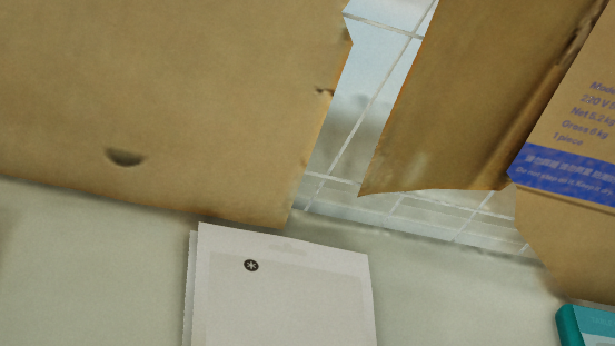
Between the spot at 454,115 and the spot at 146,6, the object deeper in the scene is the spot at 454,115.
The distance between the lens and the spot at 564,112 is 548mm.
The distance from the camera to the spot at 250,312 is 546mm.
Seen from the camera, the spot at 80,46 lies at a depth of 500mm.
Seen from the camera, the spot at 232,164 lies at a depth of 567mm.
The 3D distance between the spot at 146,6 and the spot at 454,115 comes to 203mm.
